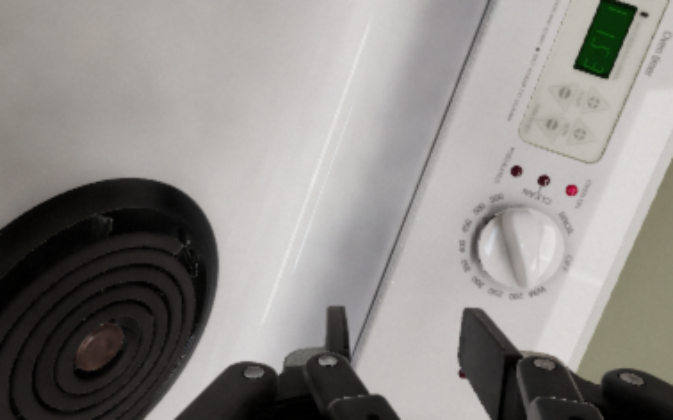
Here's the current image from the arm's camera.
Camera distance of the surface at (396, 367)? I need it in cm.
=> 31.0
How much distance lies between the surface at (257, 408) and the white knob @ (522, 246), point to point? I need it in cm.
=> 21.7
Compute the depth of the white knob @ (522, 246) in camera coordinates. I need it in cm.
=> 27.7
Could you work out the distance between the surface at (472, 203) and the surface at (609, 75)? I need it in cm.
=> 11.1
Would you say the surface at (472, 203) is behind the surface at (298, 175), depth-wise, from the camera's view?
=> nope
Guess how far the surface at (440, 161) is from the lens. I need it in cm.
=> 30.5
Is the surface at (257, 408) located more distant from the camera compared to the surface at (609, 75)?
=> nope
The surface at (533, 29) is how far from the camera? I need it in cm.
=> 29.8
